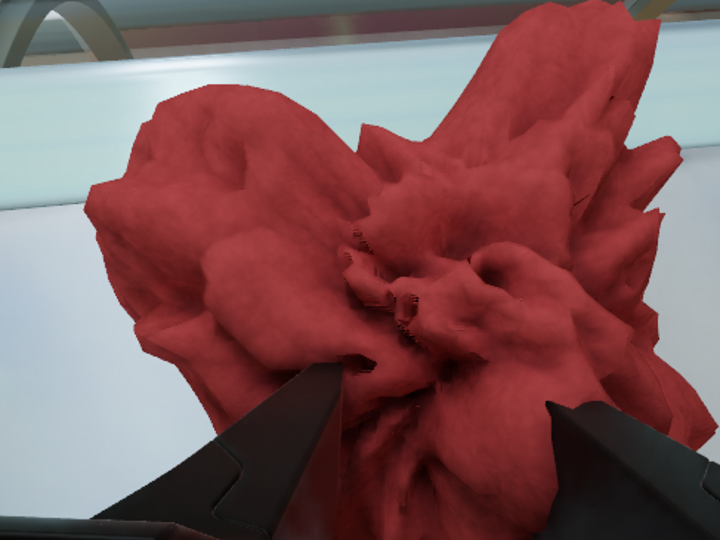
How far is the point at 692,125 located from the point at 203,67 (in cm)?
19.1

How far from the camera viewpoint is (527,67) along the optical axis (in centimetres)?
12.1

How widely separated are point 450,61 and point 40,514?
216 mm

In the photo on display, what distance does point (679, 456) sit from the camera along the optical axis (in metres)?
0.073

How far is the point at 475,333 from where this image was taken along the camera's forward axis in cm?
9.9

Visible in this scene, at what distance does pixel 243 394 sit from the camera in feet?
0.341

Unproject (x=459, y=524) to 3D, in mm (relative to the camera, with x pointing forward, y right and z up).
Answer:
(101, 14, -37)

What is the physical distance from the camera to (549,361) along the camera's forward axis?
0.311 feet

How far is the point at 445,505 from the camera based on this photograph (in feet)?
0.336

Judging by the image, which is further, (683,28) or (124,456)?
(683,28)

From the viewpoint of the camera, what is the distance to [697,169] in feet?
0.828

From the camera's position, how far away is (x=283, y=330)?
3.95 inches

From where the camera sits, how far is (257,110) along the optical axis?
0.351ft

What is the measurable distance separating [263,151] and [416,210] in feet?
0.082

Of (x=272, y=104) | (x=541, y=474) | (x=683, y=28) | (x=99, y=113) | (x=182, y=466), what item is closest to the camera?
(x=182, y=466)

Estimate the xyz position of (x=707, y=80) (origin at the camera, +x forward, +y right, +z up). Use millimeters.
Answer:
(280, 140, 76)

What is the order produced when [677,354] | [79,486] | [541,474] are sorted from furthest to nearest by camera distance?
[677,354]
[79,486]
[541,474]

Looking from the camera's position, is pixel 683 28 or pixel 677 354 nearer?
pixel 677 354

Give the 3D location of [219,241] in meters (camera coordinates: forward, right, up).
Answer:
(0.101, -0.021, 0.004)

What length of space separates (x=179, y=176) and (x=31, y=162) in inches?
6.25

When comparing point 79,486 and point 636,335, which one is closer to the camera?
point 636,335

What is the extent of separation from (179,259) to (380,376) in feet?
0.118

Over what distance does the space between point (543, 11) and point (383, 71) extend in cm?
15.5
